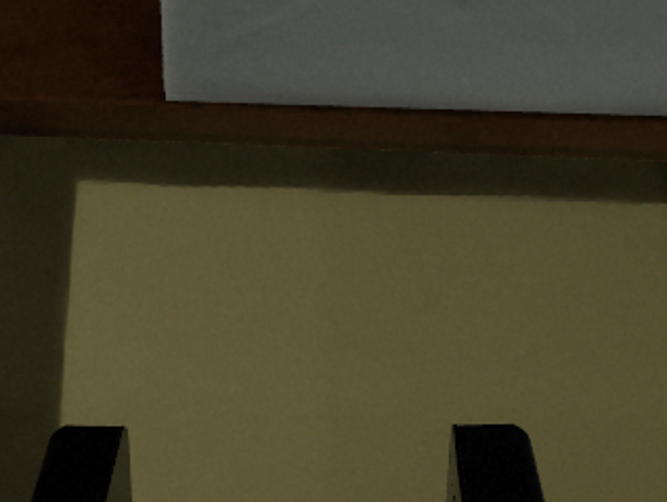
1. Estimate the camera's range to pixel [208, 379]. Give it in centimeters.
37.7
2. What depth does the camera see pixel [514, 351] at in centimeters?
38.5
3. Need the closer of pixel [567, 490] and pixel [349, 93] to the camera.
pixel [349, 93]
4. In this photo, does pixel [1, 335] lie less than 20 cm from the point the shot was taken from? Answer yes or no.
No.
